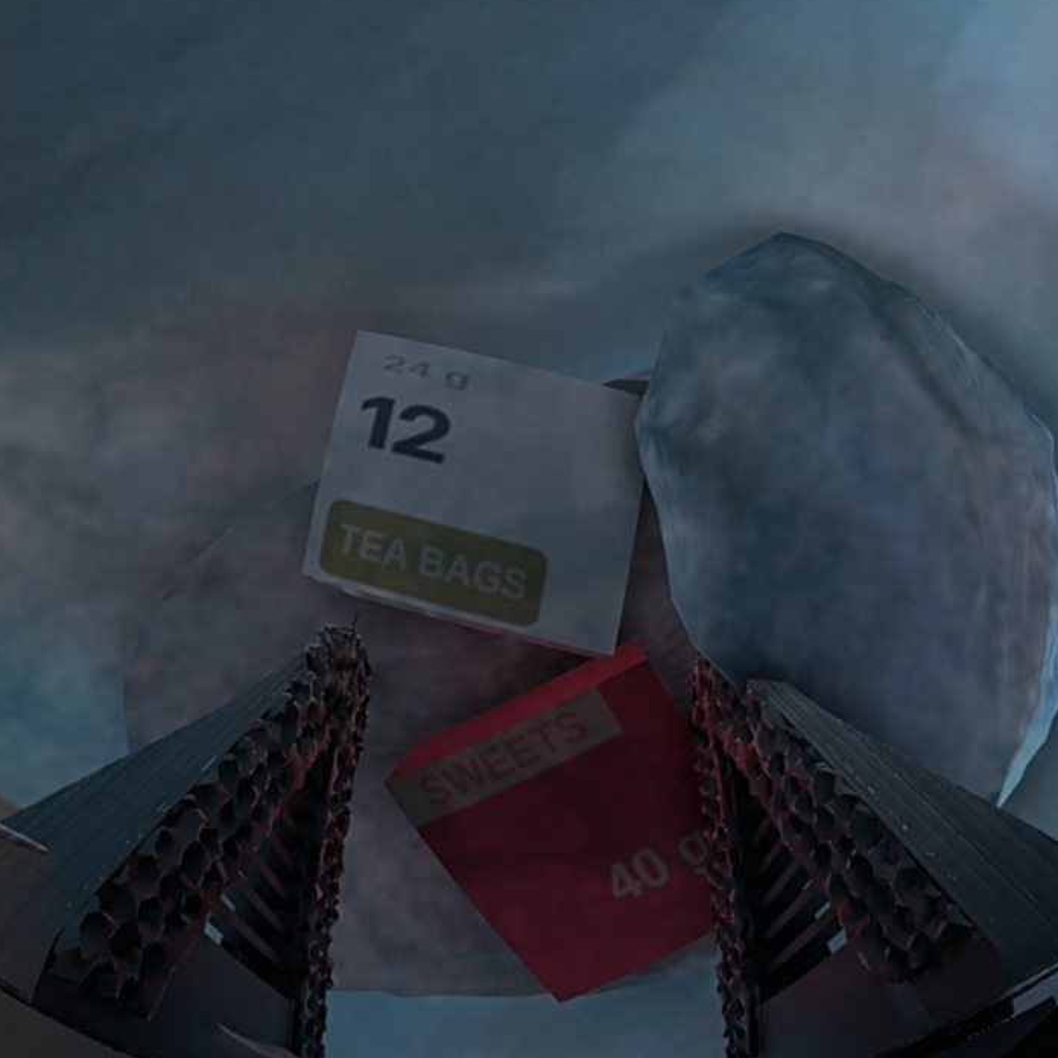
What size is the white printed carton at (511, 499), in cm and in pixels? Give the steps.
Real size: about 5.4 cm
Edges: (325, 455), (635, 529)
Size in the image = sqrt((635 - 325)^2 + (529 - 455)^2) = 319 px
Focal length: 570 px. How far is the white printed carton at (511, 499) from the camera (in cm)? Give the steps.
Depth = focal length * real size / size in the image = 570 * 5.4 / 319 = 9.6 cm
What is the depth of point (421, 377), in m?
0.095
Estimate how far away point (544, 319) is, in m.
0.139
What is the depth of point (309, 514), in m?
0.124
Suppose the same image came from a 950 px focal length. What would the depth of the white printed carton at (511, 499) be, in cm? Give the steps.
Depth = focal length * real size / size in the image = 950 * 5.4 / 319 = 16.1 cm
